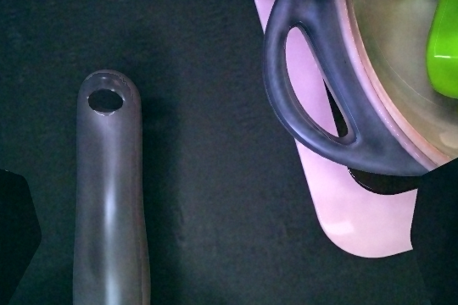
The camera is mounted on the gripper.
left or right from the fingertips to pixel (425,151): right
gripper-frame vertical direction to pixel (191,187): down
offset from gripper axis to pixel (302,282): 2 cm right / 11 cm down
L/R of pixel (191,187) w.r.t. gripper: left
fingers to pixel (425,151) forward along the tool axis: 4 cm
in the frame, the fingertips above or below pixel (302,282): above
